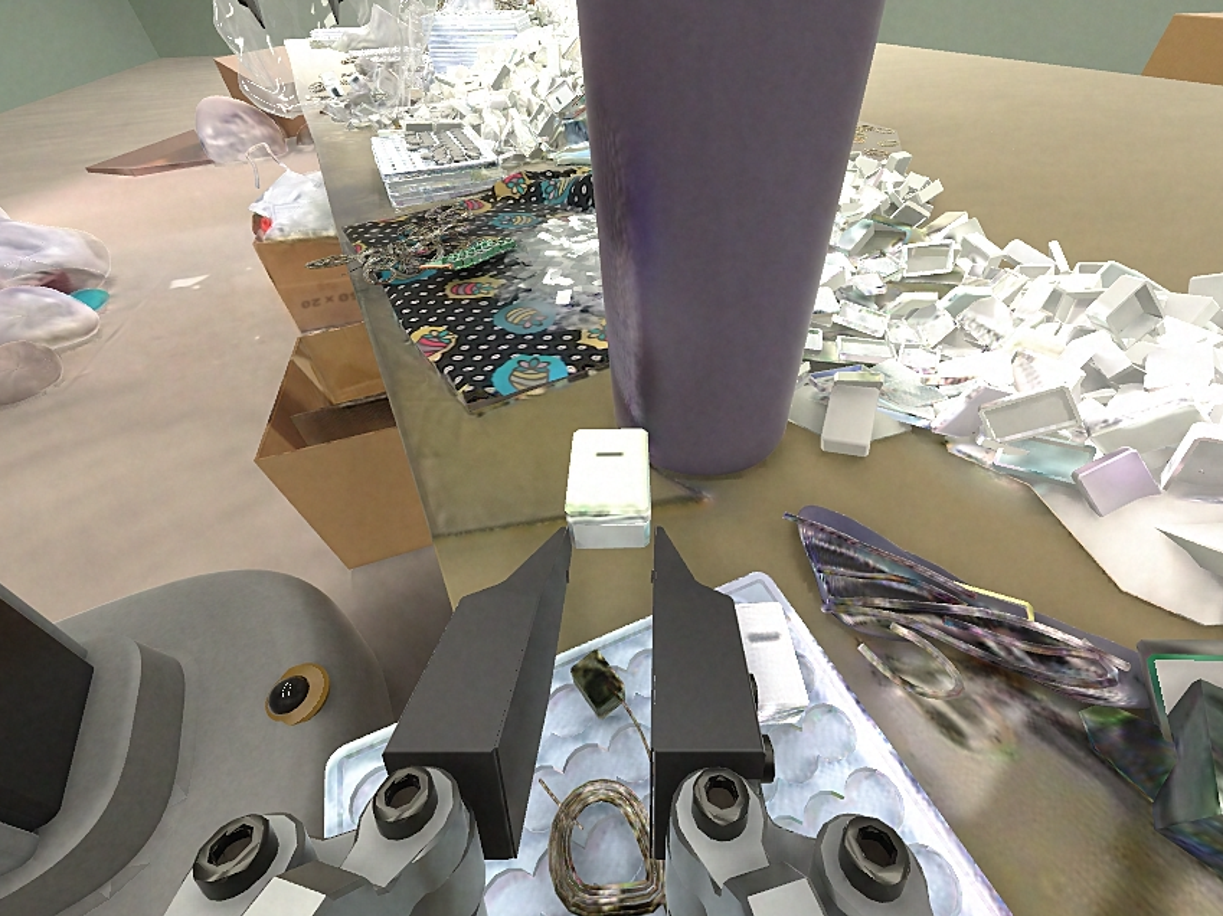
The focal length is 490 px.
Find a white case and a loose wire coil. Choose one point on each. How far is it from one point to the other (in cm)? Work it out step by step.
White case: at (620, 481), depth ~ 10.9 cm
Loose wire coil: at (625, 798), depth ~ 10.9 cm
Difference across the image ~ 7.0 cm
Depth difference = 10.9 - 10.9 = 0.0 cm
Straight-line distance = sqrt(difference across the image**2 + depth difference**2) = sqrt(7.0**2 + 0.0**2) = 7.0 cm
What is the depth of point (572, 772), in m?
0.12
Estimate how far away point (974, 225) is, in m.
0.31
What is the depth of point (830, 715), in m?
0.13
